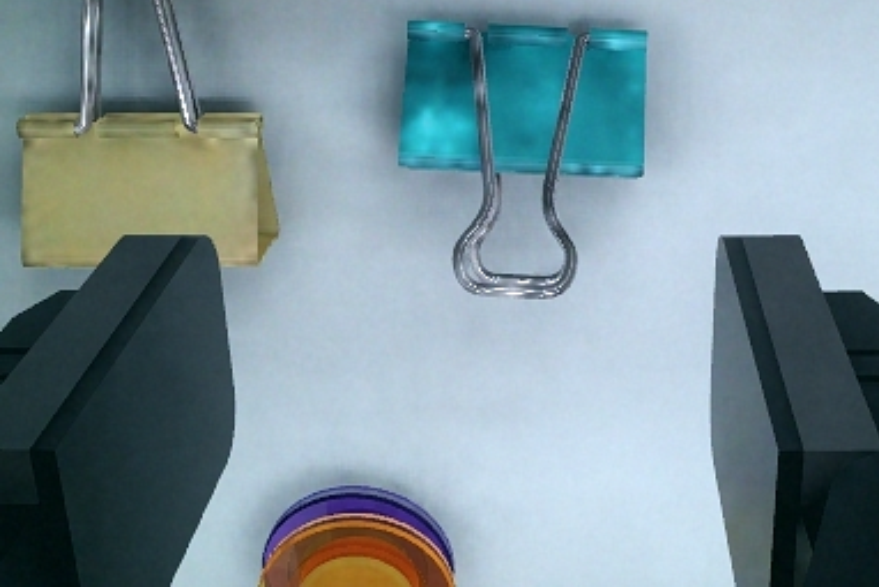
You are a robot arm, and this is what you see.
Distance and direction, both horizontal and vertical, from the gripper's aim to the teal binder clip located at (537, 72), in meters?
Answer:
right 0.004 m, then up 0.004 m
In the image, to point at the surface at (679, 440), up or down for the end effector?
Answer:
down
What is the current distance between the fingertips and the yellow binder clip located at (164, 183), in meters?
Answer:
0.083 m
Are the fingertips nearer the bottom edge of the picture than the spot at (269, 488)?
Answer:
no
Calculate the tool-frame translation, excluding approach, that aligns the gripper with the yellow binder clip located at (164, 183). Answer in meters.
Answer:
left 0.046 m, then down 0.010 m
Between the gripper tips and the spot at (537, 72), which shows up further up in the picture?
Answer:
the spot at (537, 72)
